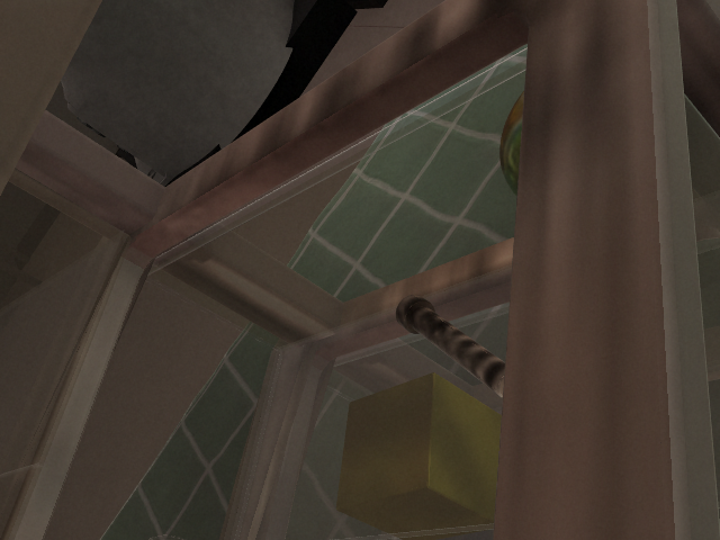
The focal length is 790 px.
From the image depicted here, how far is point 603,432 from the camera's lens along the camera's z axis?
0.072 metres

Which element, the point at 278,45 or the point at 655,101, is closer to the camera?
the point at 655,101

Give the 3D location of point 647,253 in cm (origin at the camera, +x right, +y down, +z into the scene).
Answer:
(2.9, -0.2, 7.9)

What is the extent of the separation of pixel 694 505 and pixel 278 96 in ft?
1.539

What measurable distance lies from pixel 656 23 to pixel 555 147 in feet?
0.064

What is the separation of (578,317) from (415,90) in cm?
7.0

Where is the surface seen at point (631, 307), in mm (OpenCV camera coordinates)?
(26, 4, 77)

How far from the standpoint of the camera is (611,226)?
3.31 inches

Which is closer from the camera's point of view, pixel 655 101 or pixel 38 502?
pixel 655 101

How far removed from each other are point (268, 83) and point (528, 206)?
0.419 metres

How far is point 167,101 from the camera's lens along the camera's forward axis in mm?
487

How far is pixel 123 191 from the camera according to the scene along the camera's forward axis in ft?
0.617

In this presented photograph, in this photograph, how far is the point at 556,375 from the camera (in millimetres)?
79

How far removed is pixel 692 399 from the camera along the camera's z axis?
0.071 meters

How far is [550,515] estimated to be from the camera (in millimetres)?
72

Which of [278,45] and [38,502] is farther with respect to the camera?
[278,45]

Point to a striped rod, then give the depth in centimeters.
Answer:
(422, 323), 18.3 centimeters

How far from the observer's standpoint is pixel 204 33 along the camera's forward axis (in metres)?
0.477
